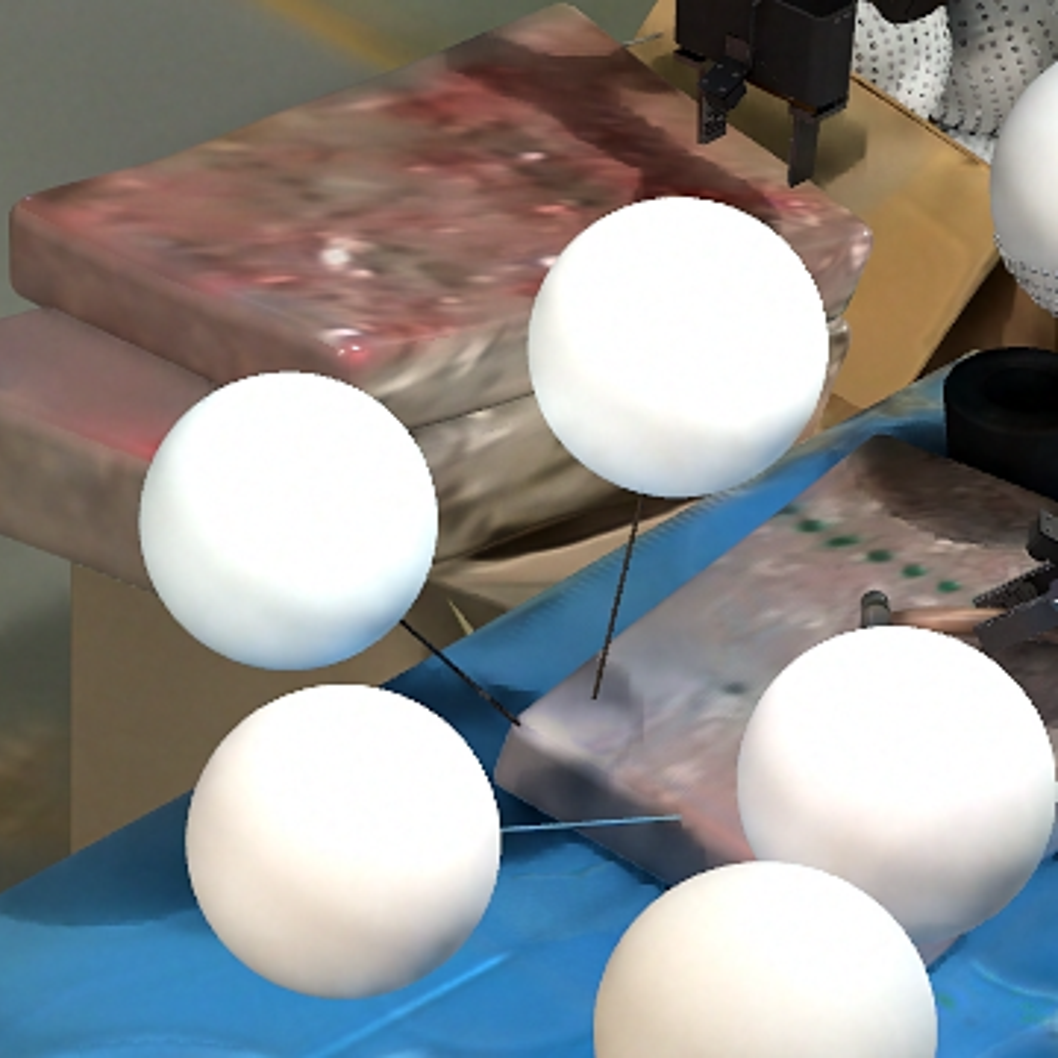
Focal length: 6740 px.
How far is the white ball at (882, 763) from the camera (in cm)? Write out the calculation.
Real span ≈ 19.7 cm
Opposite edges: (761, 698), (1045, 851)
Span in pixels = √((1045 - 761)² + (851 - 698)²) = 323 px
Distance from the camera = focal length × real span / span in pixels = 6740 × 19.7 / 323 = 411.1 cm
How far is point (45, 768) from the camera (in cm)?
580.2
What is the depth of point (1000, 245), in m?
4.62
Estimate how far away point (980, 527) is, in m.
4.76
